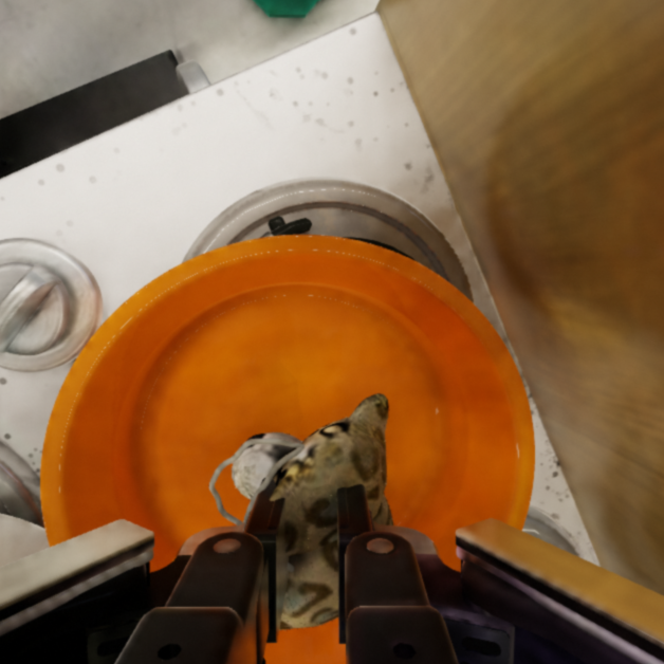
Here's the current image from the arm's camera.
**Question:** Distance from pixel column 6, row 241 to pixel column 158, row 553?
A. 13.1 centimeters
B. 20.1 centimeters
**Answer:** A.

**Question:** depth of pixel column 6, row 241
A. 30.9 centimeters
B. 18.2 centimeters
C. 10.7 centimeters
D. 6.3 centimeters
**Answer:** B.

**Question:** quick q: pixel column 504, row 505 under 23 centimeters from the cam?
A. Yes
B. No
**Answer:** A.

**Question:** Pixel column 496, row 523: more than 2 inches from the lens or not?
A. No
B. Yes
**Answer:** B.

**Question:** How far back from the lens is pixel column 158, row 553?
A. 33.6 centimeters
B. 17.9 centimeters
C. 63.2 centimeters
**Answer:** B.

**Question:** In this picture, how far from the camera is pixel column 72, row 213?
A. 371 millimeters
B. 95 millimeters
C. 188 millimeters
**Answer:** C.

